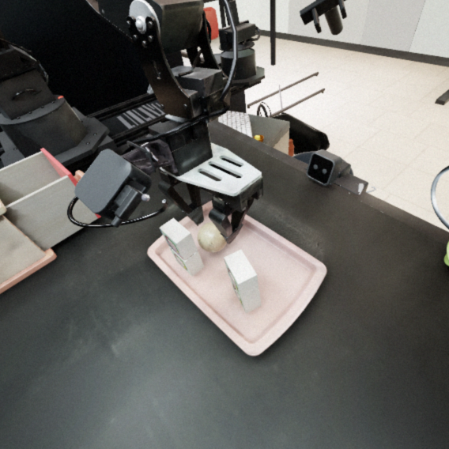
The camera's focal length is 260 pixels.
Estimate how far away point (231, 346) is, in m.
0.286
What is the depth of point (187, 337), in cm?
29.6
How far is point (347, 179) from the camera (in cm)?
46.6
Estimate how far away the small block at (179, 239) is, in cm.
31.9
